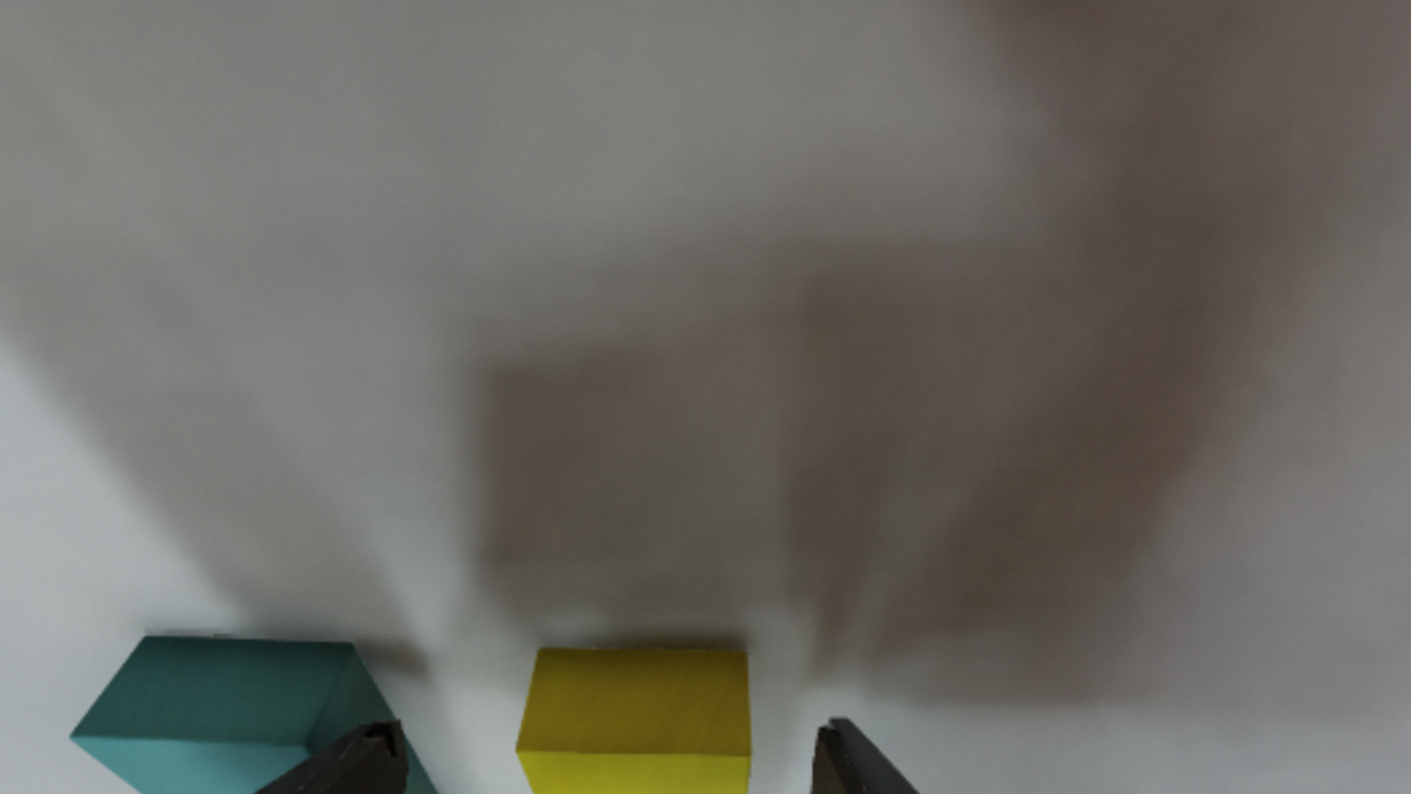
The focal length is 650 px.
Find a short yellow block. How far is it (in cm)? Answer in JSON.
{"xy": [629, 757], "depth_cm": 7.9}
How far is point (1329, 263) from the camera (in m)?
0.051
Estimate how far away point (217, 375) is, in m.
0.061
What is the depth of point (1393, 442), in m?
0.063
